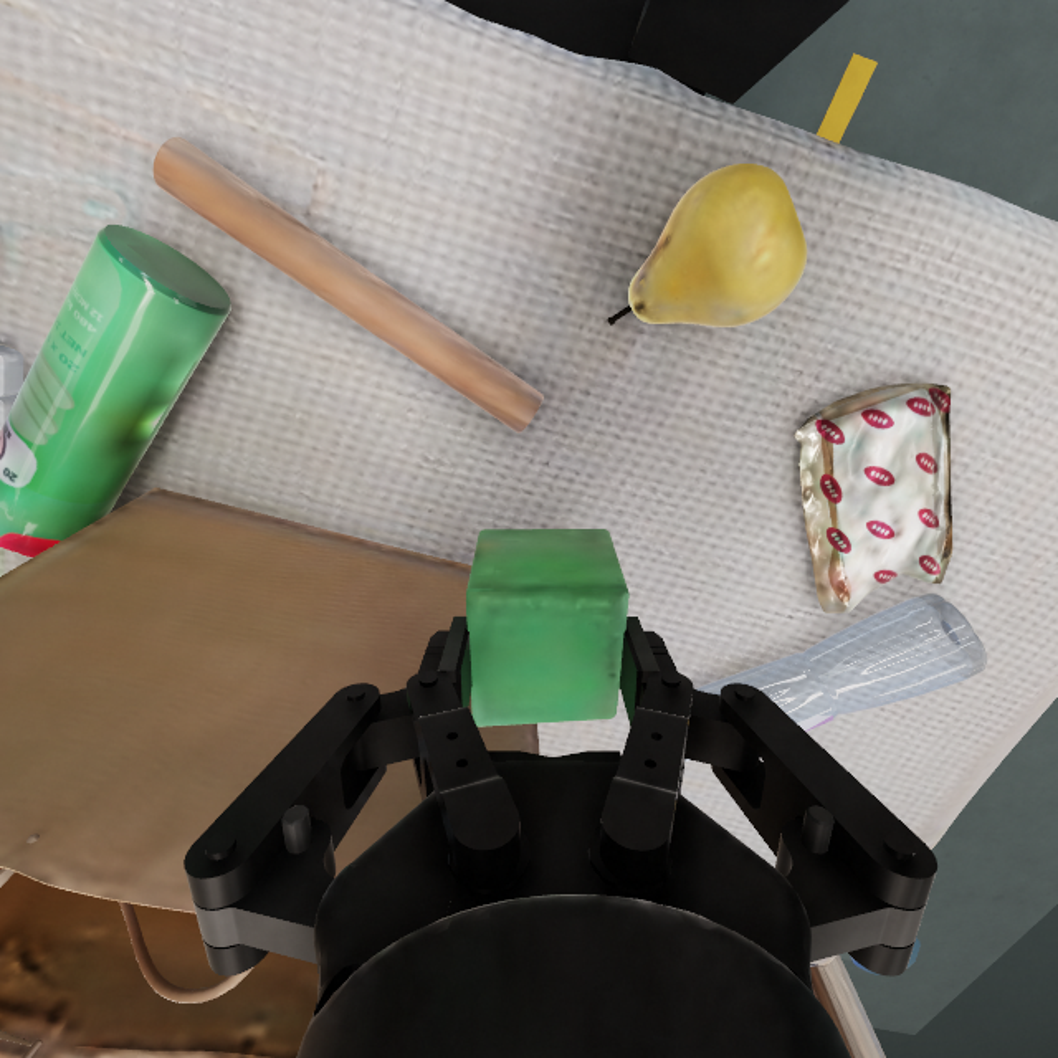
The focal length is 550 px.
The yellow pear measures 7 cm across.
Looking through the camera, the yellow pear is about 27 cm away.
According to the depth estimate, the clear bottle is 39 cm from the camera.
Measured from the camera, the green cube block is 18 cm away.
